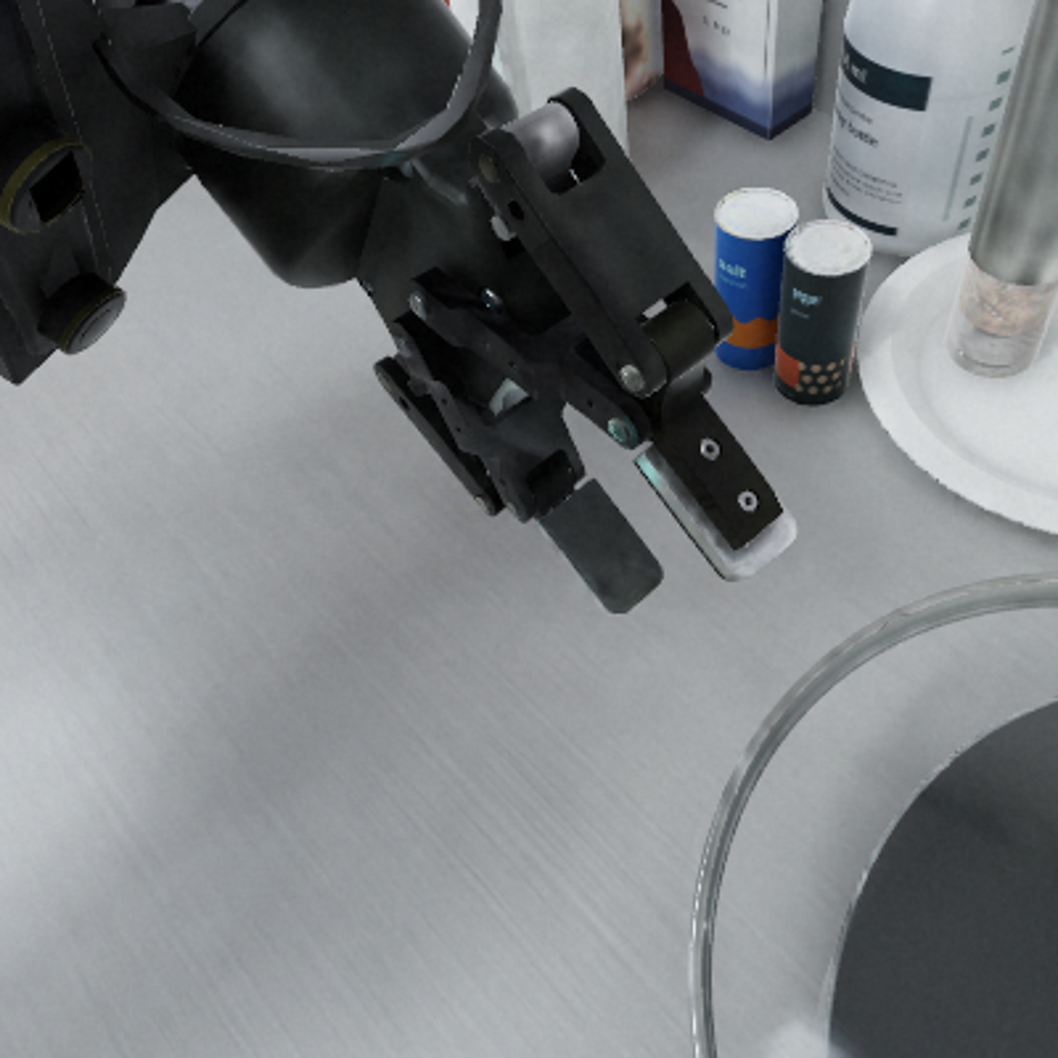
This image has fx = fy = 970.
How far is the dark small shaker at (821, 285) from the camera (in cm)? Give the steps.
True span ~ 9.5 cm
Endpoints: (802, 404), (833, 220)
Span in pixels = sqrt((833 - 802)**2 + (404 - 220)**2) = 187 px
Depth = focal length * true span / span in pixels = 970 * 9.5 / 187 = 49.3 cm
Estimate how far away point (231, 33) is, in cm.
20.4
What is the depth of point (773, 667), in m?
0.429
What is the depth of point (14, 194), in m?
0.172
